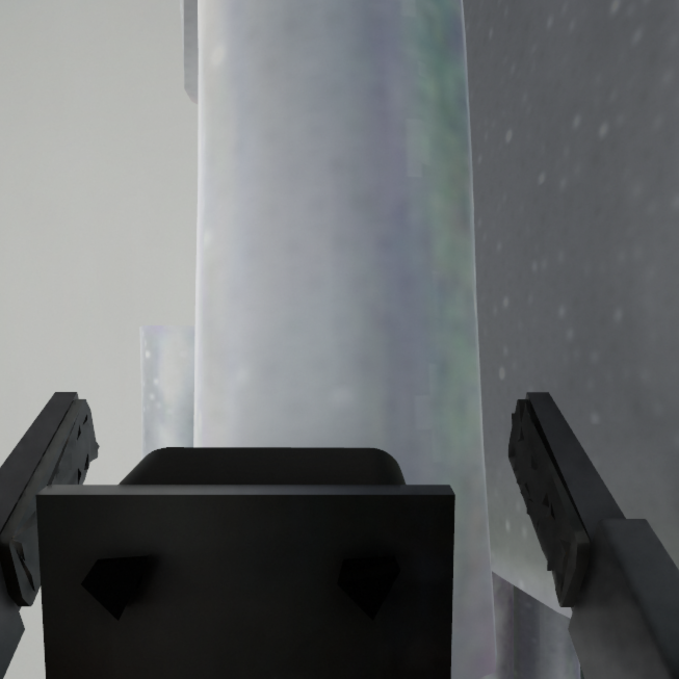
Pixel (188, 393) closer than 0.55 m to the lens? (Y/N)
Y

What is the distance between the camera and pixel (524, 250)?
0.189 m, roughly.

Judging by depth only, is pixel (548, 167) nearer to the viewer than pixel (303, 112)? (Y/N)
N

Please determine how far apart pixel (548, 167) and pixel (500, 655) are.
Straight line: 0.307 m.

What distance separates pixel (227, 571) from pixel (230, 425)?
~0.062 m

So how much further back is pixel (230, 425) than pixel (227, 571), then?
The gap is 0.061 m.

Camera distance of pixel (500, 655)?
About 0.386 m.

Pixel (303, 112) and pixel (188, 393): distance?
About 0.234 m apart.

